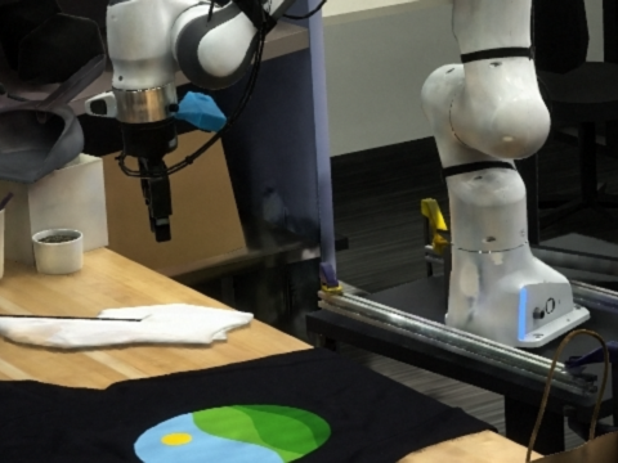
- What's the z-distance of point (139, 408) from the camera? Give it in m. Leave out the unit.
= 3.60
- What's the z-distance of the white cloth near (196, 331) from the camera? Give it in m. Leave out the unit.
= 3.89
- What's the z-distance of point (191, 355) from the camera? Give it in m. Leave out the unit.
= 3.81
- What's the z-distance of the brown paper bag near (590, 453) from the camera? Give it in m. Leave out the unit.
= 2.60
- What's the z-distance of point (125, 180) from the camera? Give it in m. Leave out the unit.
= 4.89
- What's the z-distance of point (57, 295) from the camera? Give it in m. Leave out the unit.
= 4.12
